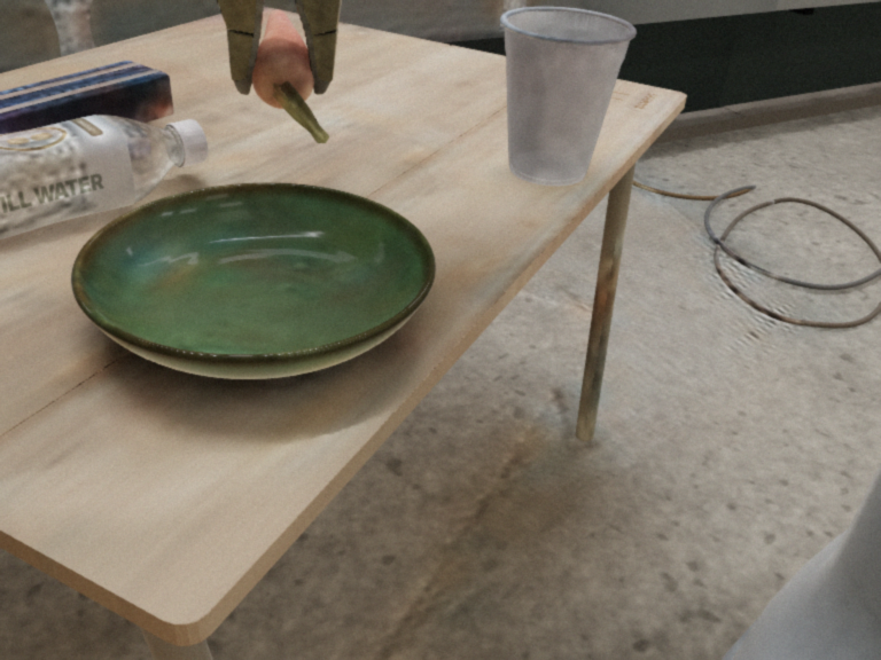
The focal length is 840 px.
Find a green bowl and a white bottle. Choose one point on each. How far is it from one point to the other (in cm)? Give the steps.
Green bowl: at (356, 276), depth ≈ 52.1 cm
White bottle: at (88, 159), depth ≈ 56.1 cm
Offset in the image plane ≈ 19.9 cm
Depth offset = 56.1 - 52.1 = 4.0 cm
Straight-line distance = sqrt(offset in the image plane^2 + depth offset^2) = sqrt(19.9^2 + 4.0^2) = 20.3 cm
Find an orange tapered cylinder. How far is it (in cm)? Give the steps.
Position in the image: (272, 72)
Opposite edges: (253, 88), (311, 73)
Apparent size = sqrt((311 - 253)^2 + (88 - 73)^2) = 60 px
Real size ≈ 3.9 cm
Distance = focal length * real size / apparent size = 840 * 3.9 / 60 = 54.6 cm
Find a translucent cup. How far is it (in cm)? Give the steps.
Position in the image: (548, 116)
Opposite edges: (568, 8), (568, 185)
Apparent size = 185 - 8 = 177 px
Real size ≈ 14.4 cm
Distance = focal length * real size / apparent size = 840 * 14.4 / 177 = 68.3 cm
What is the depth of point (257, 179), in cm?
65.9
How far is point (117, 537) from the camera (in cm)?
35.1
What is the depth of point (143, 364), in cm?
45.1
